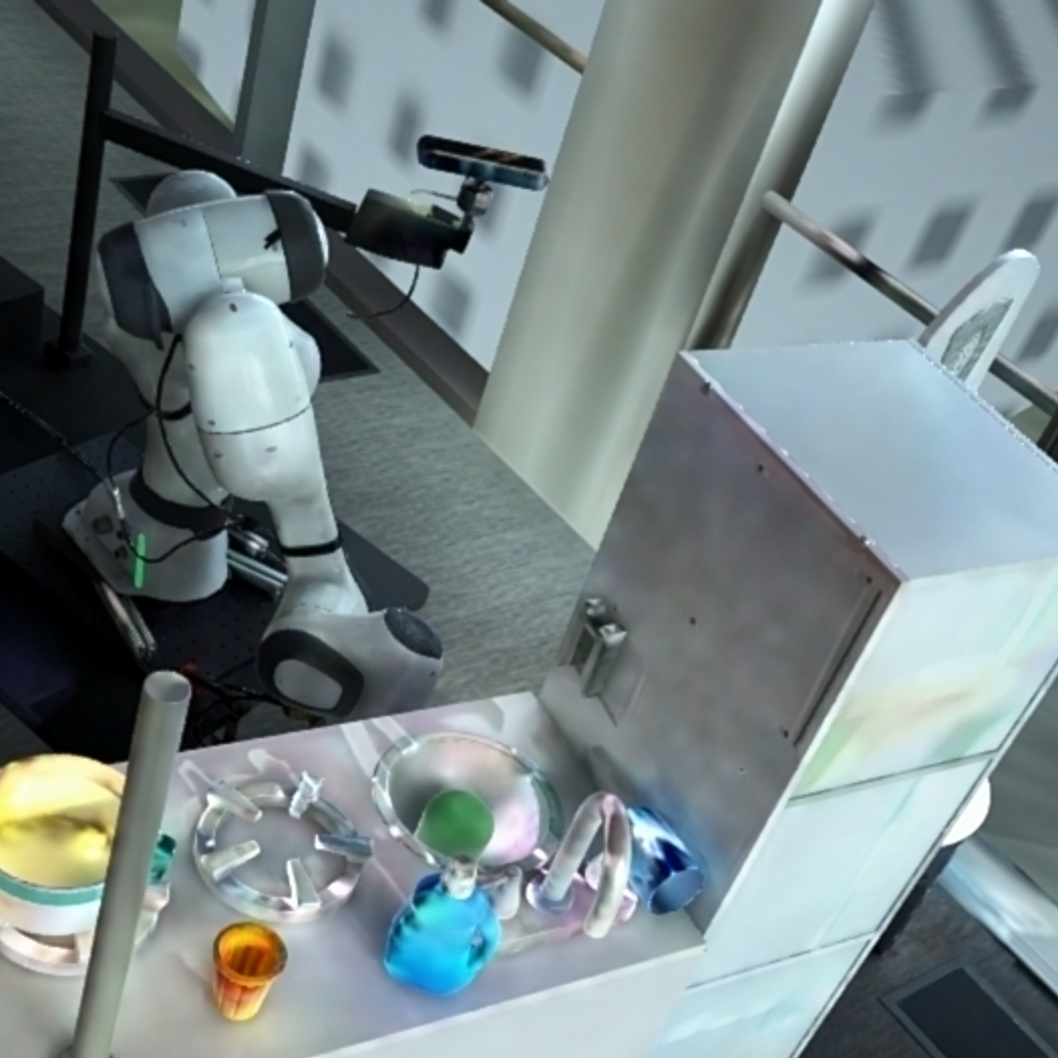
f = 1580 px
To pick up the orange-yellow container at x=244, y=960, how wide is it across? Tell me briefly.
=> About 4.6 centimetres.
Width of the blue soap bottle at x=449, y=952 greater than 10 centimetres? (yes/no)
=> No.
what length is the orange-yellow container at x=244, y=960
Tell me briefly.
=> Roughly 6.7 centimetres.
